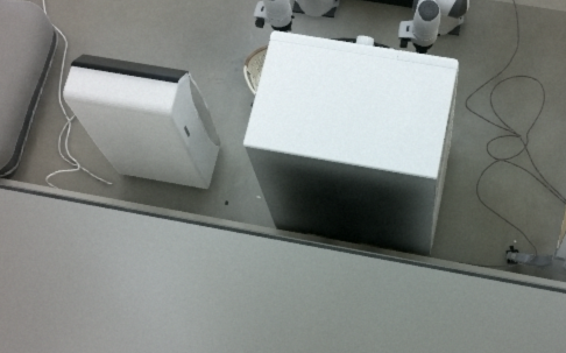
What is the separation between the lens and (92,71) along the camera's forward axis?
3.262 meters

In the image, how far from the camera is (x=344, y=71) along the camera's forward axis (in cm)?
305.5

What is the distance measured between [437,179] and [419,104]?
23.1 centimetres

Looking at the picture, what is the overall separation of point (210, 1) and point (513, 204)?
146.6 centimetres

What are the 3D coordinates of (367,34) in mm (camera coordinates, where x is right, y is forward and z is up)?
(334, 4002, 562)

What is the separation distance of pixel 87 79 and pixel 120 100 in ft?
0.435

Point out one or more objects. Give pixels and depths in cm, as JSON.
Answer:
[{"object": "air cleaner", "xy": [178, 124], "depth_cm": 328.7}]

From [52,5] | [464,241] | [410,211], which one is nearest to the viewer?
[410,211]

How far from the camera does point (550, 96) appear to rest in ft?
12.540

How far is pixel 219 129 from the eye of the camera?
3.925 meters

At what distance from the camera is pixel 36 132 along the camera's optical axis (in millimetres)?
4007

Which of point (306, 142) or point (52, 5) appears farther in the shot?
point (52, 5)

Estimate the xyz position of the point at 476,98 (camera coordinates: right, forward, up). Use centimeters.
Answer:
(74.3, 385.2, 30.0)

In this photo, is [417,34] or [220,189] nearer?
[417,34]

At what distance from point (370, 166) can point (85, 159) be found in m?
1.426

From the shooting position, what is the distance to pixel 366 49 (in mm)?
3074

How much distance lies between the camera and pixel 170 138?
3368 mm

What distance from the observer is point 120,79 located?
10.633 feet
